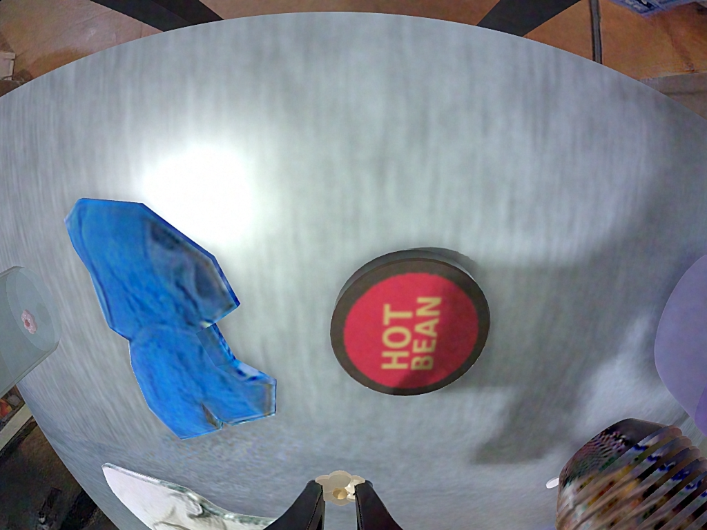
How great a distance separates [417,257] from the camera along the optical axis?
0.417 feet

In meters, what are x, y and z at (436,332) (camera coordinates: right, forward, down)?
(0.036, 0.137, 0.029)

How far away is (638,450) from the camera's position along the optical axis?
0.434 feet

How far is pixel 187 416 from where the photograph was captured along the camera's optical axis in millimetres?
168

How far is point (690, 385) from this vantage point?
0.336ft

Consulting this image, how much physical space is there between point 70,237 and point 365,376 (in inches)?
6.88

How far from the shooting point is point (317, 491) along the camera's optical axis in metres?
0.093

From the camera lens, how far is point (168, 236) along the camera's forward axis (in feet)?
0.440

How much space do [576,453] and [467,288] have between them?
0.629 feet

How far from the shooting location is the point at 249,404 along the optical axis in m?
0.160

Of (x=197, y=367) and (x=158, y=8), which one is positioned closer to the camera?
(x=197, y=367)

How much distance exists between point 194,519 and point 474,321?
0.300m

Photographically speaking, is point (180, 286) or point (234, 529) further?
point (234, 529)

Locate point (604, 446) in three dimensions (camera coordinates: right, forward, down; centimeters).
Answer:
(17.8, 16.0, 12.9)

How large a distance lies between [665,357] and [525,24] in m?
0.430

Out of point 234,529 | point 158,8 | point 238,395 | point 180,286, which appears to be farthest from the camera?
point 158,8

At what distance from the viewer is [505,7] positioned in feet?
1.045
